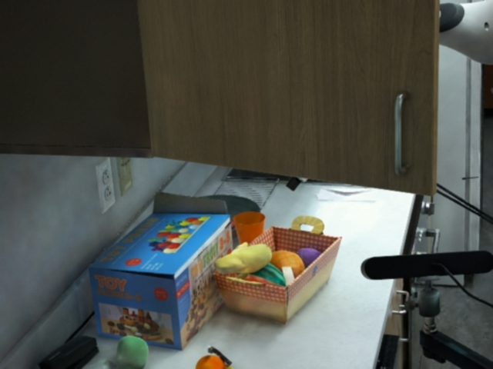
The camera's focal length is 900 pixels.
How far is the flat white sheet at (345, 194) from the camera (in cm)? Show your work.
True size ≈ 17.1 cm
Edges: (315, 194), (377, 194)
Size in pixels = 377 - 315 = 62 px
Distance = focal length × true size / size in pixels = 900 × 17.1 / 62 = 248.2 cm
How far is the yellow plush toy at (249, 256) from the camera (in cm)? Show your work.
True size ≈ 11.4 cm
Edges: (223, 273), (267, 245)
Size in pixels = √((267 - 223)² + (273 - 245)²) = 52 px
Distance = focal length × true size / size in pixels = 900 × 11.4 / 52 = 197.3 cm
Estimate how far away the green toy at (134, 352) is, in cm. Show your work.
True size ≈ 6.1 cm
Edges: (116, 352), (147, 352)
Size in pixels = 147 - 116 = 31 px
Distance = focal length × true size / size in pixels = 900 × 6.1 / 31 = 177.1 cm
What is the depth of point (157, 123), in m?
1.39
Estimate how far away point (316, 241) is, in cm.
206.3
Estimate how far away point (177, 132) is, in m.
1.37
